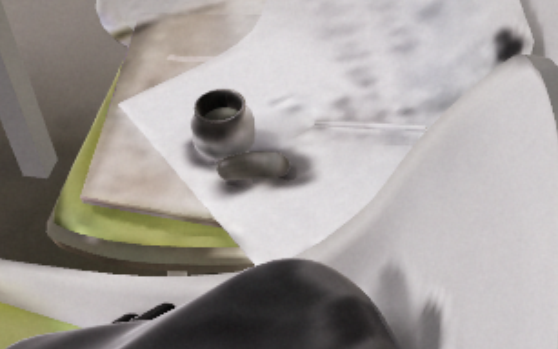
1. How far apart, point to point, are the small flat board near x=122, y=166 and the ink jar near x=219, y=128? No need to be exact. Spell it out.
four inches
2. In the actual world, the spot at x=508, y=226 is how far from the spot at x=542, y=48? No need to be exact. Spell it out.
twenty-one inches
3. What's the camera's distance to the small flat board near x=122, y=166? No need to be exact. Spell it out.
thirty-four inches
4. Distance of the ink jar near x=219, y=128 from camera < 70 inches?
yep
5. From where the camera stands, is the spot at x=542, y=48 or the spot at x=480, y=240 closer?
the spot at x=480, y=240
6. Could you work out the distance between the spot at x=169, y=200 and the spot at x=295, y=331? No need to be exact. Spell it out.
sixteen inches
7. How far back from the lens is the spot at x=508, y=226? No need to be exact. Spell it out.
sixteen inches
